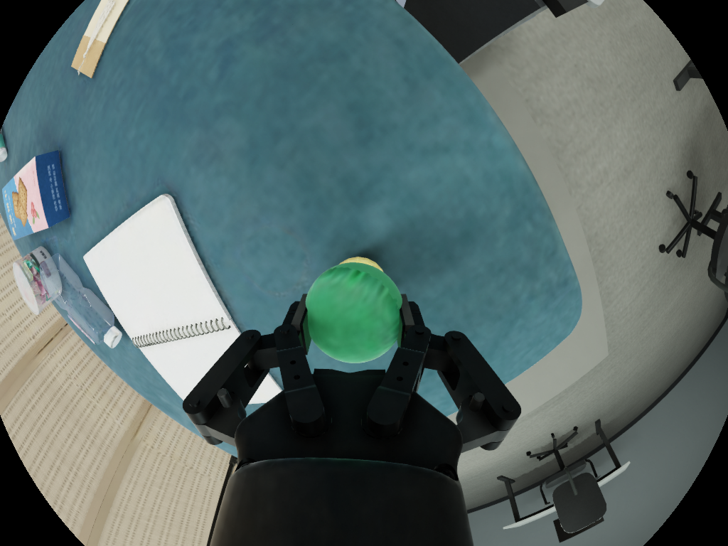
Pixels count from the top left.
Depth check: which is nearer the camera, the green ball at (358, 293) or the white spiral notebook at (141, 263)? the green ball
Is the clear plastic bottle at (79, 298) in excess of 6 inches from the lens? yes
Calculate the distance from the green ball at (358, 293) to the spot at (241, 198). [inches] 5.7 inches
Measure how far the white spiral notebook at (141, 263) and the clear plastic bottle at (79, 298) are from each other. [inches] 6.6 inches
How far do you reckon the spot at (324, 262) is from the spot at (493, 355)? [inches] 9.2 inches
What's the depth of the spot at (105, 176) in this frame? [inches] 7.4 inches
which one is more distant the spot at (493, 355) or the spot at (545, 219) the spot at (493, 355)
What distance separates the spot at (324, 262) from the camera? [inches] 9.4 inches
